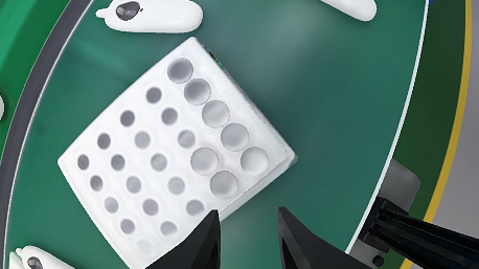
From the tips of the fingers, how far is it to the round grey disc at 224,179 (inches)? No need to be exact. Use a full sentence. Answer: Measured at the fingertips, my distance to the round grey disc at 224,179 is 2 inches.
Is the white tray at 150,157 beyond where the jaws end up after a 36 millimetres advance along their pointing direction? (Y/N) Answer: Y
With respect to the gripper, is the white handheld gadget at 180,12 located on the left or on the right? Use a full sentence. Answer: With respect to the fingers, the white handheld gadget at 180,12 is located on the left.
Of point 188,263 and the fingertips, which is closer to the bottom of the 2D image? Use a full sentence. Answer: Point 188,263 is closer to the bottom edge than the fingertips.
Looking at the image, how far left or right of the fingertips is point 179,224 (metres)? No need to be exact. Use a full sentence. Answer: Centering the tool tip on point 179,224 calls for a sideways translation of 0.05 metres left.
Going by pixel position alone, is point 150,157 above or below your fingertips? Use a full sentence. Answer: Point 150,157 appears above the fingertips in the picture.
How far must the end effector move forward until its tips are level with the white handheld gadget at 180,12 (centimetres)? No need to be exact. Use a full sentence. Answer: To be level with the white handheld gadget at 180,12, the gripper must still advance 13 centimetres.
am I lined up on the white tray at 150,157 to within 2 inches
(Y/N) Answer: N
